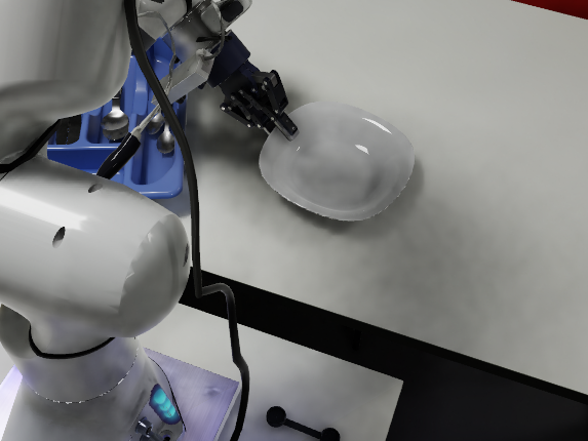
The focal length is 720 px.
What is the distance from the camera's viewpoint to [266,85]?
1.00 m

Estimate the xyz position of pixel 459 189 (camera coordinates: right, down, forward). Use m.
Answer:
(0.245, -0.046, 1.060)

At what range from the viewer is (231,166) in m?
1.07

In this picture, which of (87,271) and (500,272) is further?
(500,272)

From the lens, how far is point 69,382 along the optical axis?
62.0 centimetres

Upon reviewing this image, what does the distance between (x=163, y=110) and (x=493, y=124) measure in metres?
0.79

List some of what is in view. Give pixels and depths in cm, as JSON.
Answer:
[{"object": "white deep plate", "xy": [316, 174], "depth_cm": 106.1}]

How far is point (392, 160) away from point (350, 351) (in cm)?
76.0

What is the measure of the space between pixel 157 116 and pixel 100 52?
0.66 meters

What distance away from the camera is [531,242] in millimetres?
1007

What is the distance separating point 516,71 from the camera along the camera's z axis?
122.0 centimetres

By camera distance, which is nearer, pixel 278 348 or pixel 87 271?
pixel 87 271

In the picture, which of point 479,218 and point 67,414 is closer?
point 67,414

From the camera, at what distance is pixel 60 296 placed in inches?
18.72

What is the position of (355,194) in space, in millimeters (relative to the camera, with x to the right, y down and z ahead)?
(89, -38, 1042)

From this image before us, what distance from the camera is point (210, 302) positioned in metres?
1.77

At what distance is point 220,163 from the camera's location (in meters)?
1.07

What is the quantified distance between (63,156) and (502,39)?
77.0 cm
